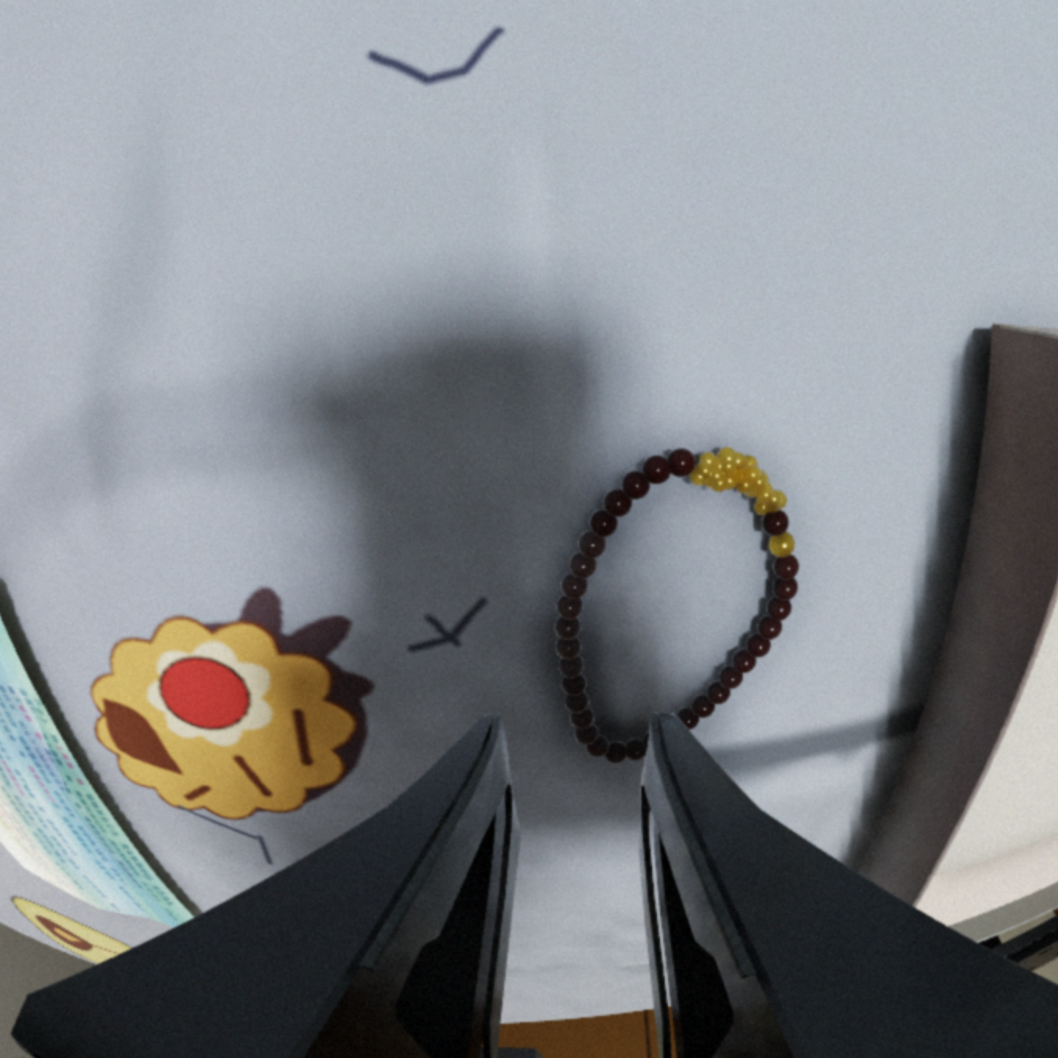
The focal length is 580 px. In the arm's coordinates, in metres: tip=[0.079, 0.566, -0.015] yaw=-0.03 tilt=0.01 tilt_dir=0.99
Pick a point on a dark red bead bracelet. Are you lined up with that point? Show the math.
Dark red bead bracelet: at (727, 472)
Spot straight below the gripper: (574, 650)
Offset right in the picture ≈ 0.030 m
Offset up in the picture ≈ 0.038 m
Picture right, in the arm's axes = (cos(yaw), sin(yaw)) = (cos(-0.03), sin(-0.03)) = (1.000, -0.030)
Picture up, in the arm's axes = (-sin(yaw), cos(yaw)) = (0.030, 1.000)
Move = offset right · picture right + offset up · picture up = 0.030 · (1.000, -0.030) + 0.038 · (0.030, 1.000) = (0.031, 0.037) m
New position = tip + move = (0.079, 0.566) + (0.031, 0.037) = (0.110, 0.603) m
Length of the move = √(0.031² + 0.037²) = 0.048 m
Lined up (within 0.02 m)? 0.048 ≥ 0.02, so no
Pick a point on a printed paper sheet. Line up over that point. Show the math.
Printed paper sheet: at (14, 737)
Spot straight below the gripper: (574, 650)
Offset right in the picture ≈ -0.202 m
Offset up in the picture ≈ -0.051 m
Picture right, in the arm's axes = (cos(yaw), sin(yaw)) = (cos(-0.03), sin(-0.03)) = (1.000, -0.030)
Picture up, in the arm's axes = (-sin(yaw), cos(yaw)) = (0.030, 1.000)
Move = offset right · picture right + offset up · picture up = -0.202 · (1.000, -0.030) + (-0.051) · (0.030, 1.000) = (-0.204, -0.045) m
New position = tip + move = (0.079, 0.566) + (-0.204, -0.045) = (-0.125, 0.521) m
Length of the move = √((-0.204)² + (-0.045)²) = 0.209 m
Lined up before moving (within 0.02 m)? 0.209 ≥ 0.02, so no
